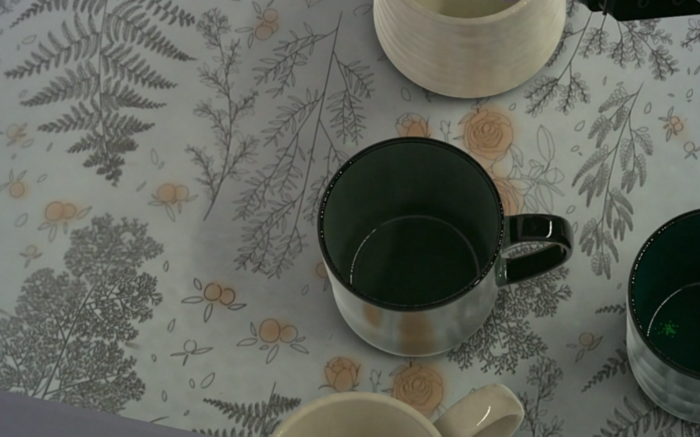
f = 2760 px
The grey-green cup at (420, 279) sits 1.42 m from the camera.
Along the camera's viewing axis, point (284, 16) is 1.48 m out.
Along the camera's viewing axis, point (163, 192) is 1.45 m out.
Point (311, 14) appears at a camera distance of 1.48 m.
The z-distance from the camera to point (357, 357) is 1.41 m.
